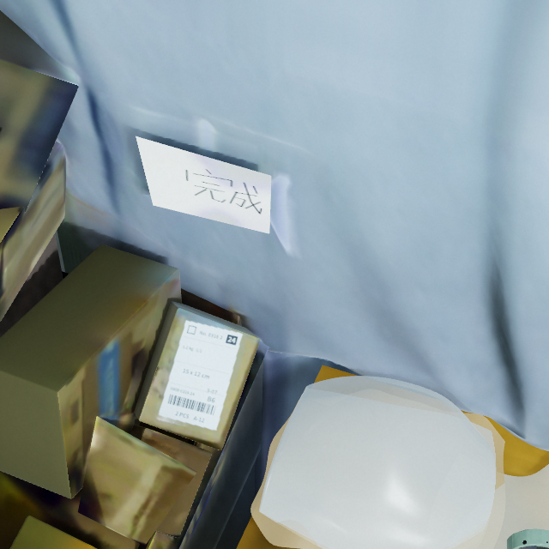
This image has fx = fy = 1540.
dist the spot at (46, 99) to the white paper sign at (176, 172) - 0.5ft
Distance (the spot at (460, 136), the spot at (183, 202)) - 1.3ft
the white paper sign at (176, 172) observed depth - 5.6ft
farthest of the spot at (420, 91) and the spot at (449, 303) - the spot at (449, 303)
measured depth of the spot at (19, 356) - 5.8ft
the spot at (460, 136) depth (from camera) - 4.8ft
